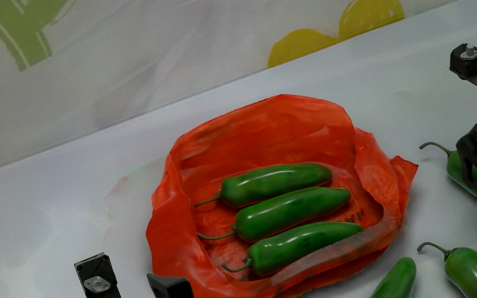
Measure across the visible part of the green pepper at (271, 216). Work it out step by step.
Real size ≈ 15.9 cm
Opposite edges: (210, 240), (345, 188)
Size in the image = √((345 − 210)² + (240 − 188)²) = 145 px
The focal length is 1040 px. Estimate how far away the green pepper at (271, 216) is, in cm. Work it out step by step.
Distance from the camera = focal length × real size / size in the image = 1040 × 15.9 / 145 = 114.0 cm
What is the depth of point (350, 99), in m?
1.279
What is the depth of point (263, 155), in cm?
120.1
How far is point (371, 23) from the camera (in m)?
1.360
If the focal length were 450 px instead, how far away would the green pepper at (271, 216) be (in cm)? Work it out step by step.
Distance from the camera = focal length × real size / size in the image = 450 × 15.9 / 145 = 49.3 cm
